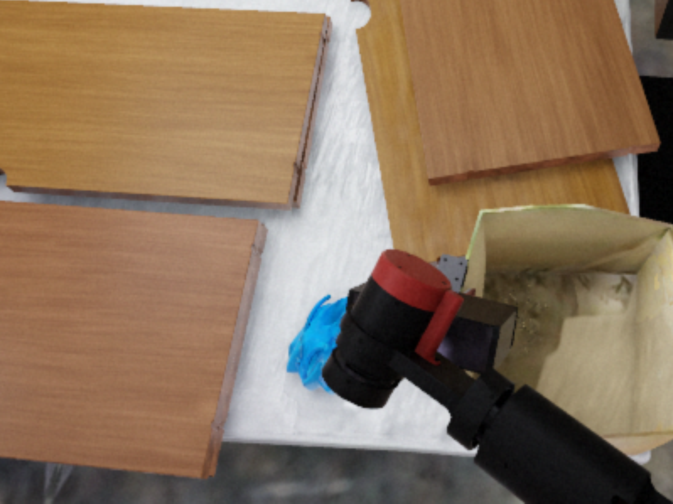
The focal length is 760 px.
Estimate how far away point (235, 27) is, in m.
1.149
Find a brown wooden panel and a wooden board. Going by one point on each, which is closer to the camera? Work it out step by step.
Brown wooden panel: at (48, 363), depth ≈ 92.8 cm
Wooden board: at (299, 194), depth ≈ 105.3 cm
Compare the depths: 92.8 < 105.3
Closer: brown wooden panel
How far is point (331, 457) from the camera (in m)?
1.598
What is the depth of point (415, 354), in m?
0.506
